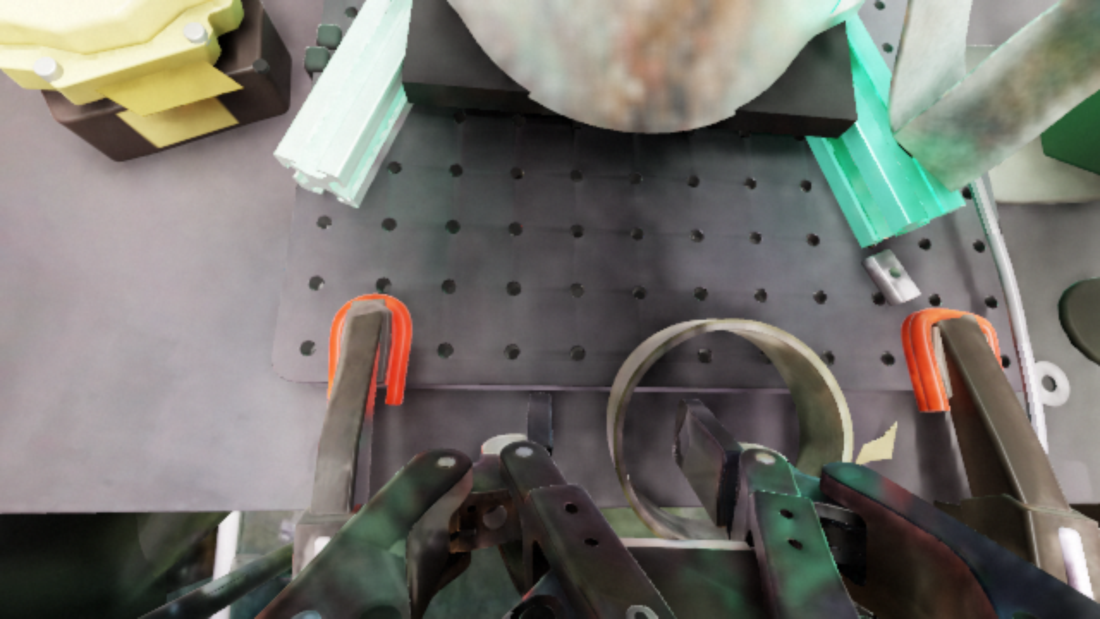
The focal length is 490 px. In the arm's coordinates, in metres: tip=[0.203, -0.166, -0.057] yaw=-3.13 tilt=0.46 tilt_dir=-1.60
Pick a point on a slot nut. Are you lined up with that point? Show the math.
Slot nut: at (879, 265)
Spot straight below the gripper: (597, 422)
Gap right in the image ≈ 0.113 m
Gap up in the image ≈ 0.067 m
Image right, in the arm's axes = (cos(yaw), sin(yaw)) = (cos(-3.13), sin(-3.13)) = (-1.000, -0.012)
Image up, in the arm's axes = (-sin(yaw), cos(yaw)) = (0.012, -1.000)
Move = gap right × image right + gap up × image up = 0.113 × (-1.000, -0.012) + 0.067 × (0.012, -1.000) = (-0.112, -0.068) m
Goal = tip + move = (0.203, -0.166) + (-0.112, -0.068) = (0.091, -0.234) m
Length of the move = √((-0.112)² + (-0.068)²) = 0.131 m
Lined up (within 0.02 m)? 0.131 ≥ 0.02, so no
